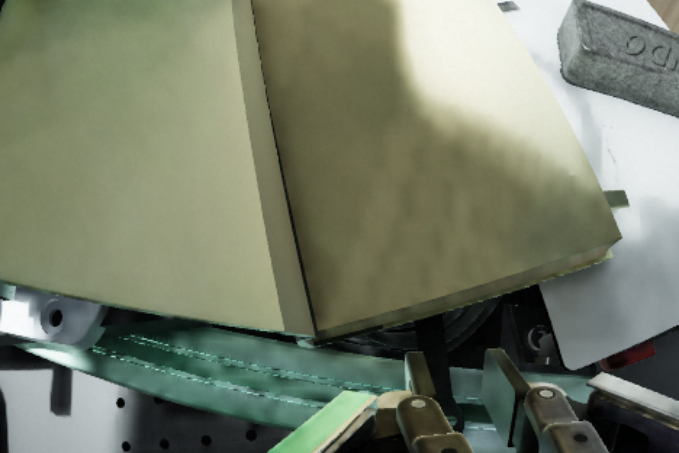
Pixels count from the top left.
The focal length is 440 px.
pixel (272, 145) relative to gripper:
left by 7.4 cm / up by 8.6 cm / forward by 3.7 cm
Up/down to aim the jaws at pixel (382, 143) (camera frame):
up
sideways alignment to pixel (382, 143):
left by 2.7 cm
